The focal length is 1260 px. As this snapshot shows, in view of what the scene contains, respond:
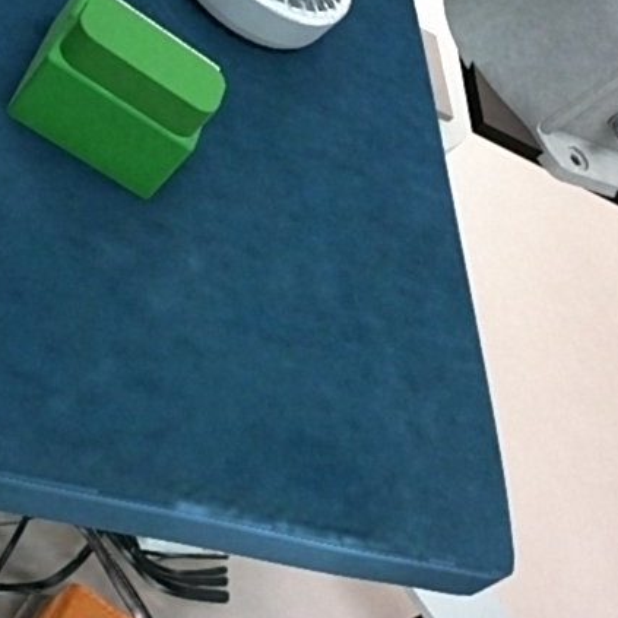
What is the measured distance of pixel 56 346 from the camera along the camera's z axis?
439 millimetres

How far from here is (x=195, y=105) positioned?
46.6 cm

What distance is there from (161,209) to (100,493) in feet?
0.430

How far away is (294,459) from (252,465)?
0.021 m

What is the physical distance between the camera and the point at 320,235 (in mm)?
556

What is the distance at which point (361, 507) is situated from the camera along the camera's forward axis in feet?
1.595

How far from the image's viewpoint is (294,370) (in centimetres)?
50.3

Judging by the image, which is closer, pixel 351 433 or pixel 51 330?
pixel 51 330

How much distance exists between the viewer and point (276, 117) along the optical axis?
1.904 feet

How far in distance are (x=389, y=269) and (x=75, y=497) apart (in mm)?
208

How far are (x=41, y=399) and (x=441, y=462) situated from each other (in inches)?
7.12

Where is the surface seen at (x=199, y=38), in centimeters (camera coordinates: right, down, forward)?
(-5.0, -12.3, 57.6)

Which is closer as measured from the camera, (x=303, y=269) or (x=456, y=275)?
(x=303, y=269)

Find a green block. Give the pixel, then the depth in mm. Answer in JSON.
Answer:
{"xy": [157, 114], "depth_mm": 471}

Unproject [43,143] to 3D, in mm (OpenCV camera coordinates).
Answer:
(-101, -63, 484)

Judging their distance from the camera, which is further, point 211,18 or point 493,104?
point 493,104

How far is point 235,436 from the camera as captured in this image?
18.38 inches

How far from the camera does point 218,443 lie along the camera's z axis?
0.460m
